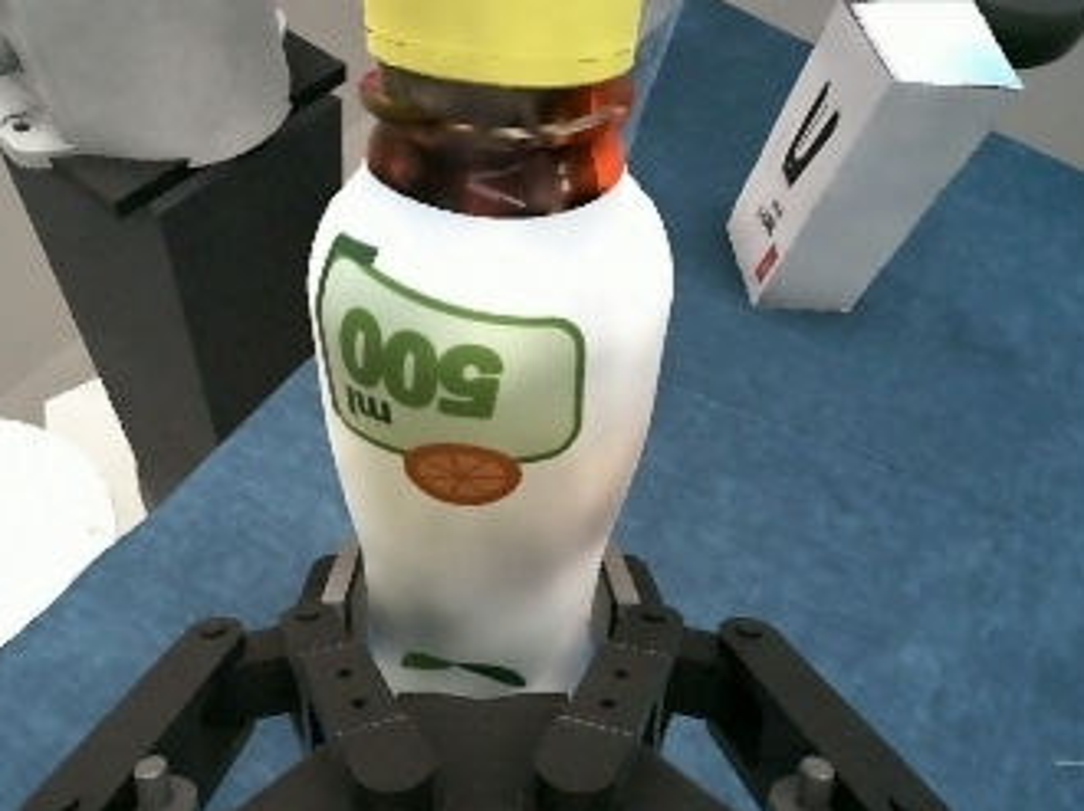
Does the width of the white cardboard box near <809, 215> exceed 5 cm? yes
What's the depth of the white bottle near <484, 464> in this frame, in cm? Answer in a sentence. The estimated depth of the white bottle near <484, 464> from the camera is 12.8 cm.
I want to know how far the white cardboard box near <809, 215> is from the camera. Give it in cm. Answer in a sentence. From the lens, the white cardboard box near <809, 215> is about 36.3 cm away.
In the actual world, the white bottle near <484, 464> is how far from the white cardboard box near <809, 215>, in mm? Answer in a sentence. The Euclidean distance from the white bottle near <484, 464> to the white cardboard box near <809, 215> measures 308 mm.
